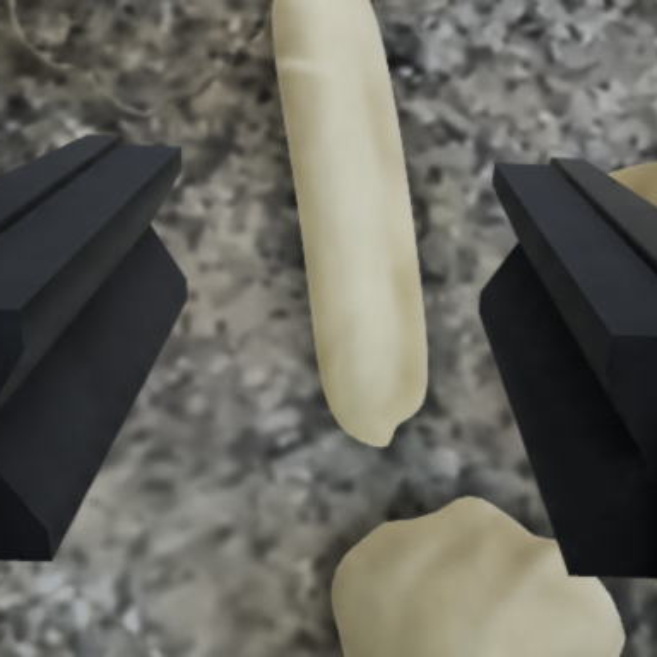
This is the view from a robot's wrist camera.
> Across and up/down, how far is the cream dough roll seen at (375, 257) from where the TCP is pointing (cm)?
right by 0.6 and down by 2.5
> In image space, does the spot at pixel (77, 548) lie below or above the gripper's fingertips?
below
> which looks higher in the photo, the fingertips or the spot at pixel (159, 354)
the fingertips
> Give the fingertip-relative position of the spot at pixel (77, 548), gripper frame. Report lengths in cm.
left by 6.1, down by 8.7 and forward by 4.5
